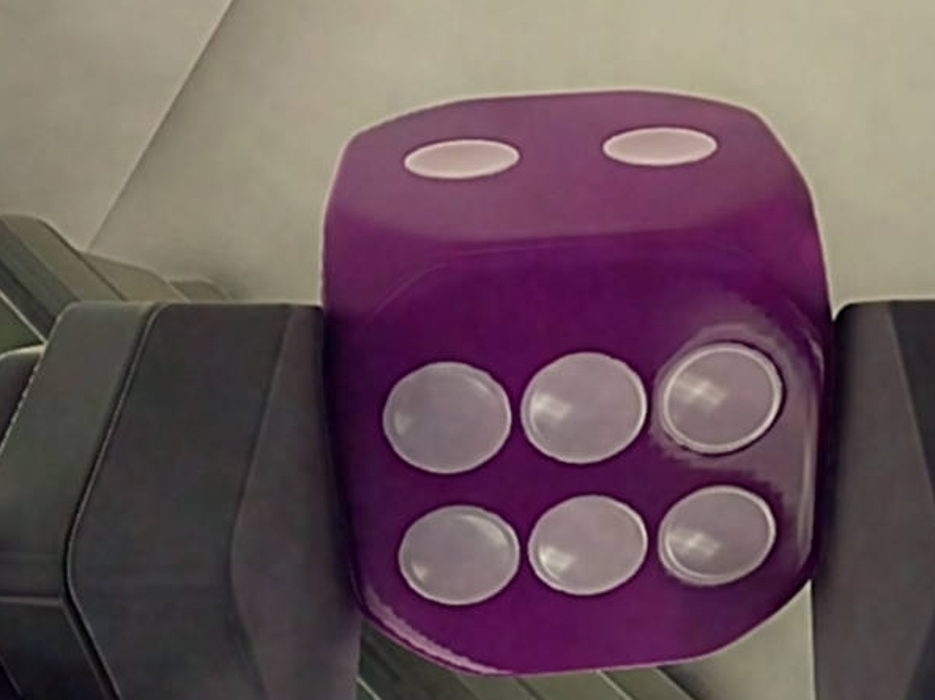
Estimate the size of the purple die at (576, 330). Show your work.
True size ~ 4.7 cm
Edge pixels: (562, 93), (596, 669)
Size in the image = sqrt((596 - 562)**2 + (669 - 93)**2) = 577 px
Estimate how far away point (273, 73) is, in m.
0.24
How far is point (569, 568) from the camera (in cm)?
8.9
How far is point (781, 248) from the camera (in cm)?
8.2
